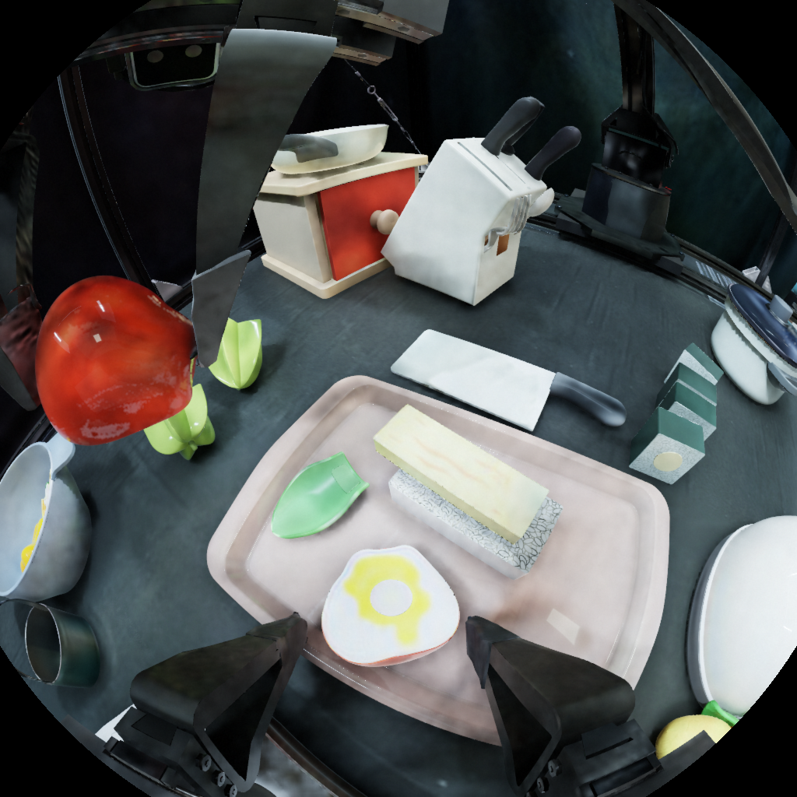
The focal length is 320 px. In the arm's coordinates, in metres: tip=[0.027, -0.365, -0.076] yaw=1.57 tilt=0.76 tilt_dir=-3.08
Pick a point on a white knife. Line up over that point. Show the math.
White knife: at (459, 370)
Where the gripper would land: (386, 624)
Offset right in the image ≈ 0.046 m
Offset up in the image ≈ 0.149 m
Image right, in the arm's axes = (cos(yaw), sin(yaw)) = (cos(1.57), sin(1.57)) = (0.001, 1.000)
Image up, in the arm's axes = (-sin(yaw), cos(yaw)) = (-1.000, 0.001)
Move = offset right × image right + offset up × image up = 0.046 × (0.001, 1.000) + 0.149 × (-1.000, 0.001) = (-0.149, 0.046) m
New position = tip + move = (0.027, -0.365) + (-0.149, 0.046) = (-0.122, -0.319) m
Length of the move = √((-0.149)² + 0.046²) = 0.156 m
Lined up already (within 0.02 m)? 0.156 ≥ 0.02, so no
